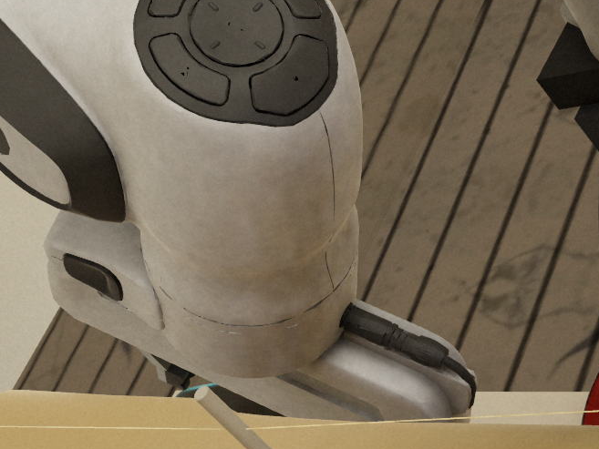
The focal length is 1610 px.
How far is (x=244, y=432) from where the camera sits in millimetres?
413

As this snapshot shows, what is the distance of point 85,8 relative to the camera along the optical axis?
0.566 m

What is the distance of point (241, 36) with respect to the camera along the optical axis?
1.768 ft

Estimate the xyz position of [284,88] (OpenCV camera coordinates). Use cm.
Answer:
(-0.5, -4.5, 53.4)

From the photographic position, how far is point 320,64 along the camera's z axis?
21.30 inches

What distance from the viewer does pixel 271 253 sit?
582 millimetres

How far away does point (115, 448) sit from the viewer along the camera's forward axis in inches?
19.57

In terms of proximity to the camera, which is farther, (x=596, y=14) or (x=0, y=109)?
(x=596, y=14)

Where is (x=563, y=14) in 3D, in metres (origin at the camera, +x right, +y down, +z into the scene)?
(0.150, -0.120, 0.924)

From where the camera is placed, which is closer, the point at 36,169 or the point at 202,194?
the point at 202,194

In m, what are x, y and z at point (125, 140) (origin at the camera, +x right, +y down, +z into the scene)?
(-0.061, -0.030, 0.566)

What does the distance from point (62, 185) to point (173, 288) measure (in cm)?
6.1

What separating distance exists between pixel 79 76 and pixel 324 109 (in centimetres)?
9.2

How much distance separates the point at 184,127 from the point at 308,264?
0.099 metres

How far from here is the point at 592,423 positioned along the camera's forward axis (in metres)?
0.699

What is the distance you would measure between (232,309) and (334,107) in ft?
0.357

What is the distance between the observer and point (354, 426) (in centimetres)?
43.7

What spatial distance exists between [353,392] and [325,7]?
0.193 metres

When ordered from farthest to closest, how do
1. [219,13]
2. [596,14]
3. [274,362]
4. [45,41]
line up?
[596,14] > [274,362] > [45,41] > [219,13]

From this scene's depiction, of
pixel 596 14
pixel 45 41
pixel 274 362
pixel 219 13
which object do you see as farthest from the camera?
pixel 596 14

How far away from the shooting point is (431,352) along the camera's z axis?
65.2 cm

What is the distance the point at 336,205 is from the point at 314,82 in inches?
2.38

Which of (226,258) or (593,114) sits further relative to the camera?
(593,114)
